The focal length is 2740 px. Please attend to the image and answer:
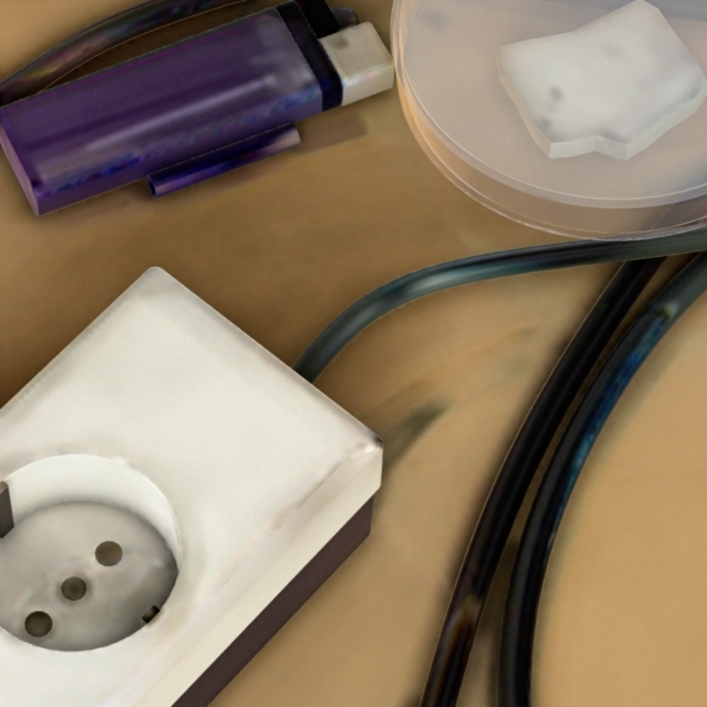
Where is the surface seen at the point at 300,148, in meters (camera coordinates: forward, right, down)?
(0.588, -0.011, -0.044)

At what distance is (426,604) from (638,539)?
4.5 centimetres

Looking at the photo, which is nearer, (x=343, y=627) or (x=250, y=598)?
(x=250, y=598)

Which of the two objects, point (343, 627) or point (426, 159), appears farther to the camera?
point (426, 159)

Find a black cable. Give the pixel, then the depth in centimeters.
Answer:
[638, 335], 56.1 centimeters

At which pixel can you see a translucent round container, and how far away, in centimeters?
[473,186], 56.0 centimeters

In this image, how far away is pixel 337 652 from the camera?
53.2 centimetres

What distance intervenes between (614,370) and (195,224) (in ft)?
0.308

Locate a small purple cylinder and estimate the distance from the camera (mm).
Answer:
(240,148), 580 mm

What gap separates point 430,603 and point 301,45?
0.128 metres

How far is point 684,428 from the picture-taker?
22.01 inches

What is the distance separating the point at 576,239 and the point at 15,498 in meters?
0.140

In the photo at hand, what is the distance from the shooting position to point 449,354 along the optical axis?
565mm

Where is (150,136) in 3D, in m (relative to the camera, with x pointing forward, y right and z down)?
(0.573, -0.043, -0.045)

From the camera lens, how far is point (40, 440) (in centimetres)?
50.4

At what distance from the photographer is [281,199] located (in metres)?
0.581

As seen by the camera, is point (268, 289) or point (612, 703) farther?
point (268, 289)

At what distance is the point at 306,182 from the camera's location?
583mm

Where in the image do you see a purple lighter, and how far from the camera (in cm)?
(250, 88), 58.0 cm

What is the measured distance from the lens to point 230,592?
49.3 centimetres

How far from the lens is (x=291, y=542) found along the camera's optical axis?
1.642 ft
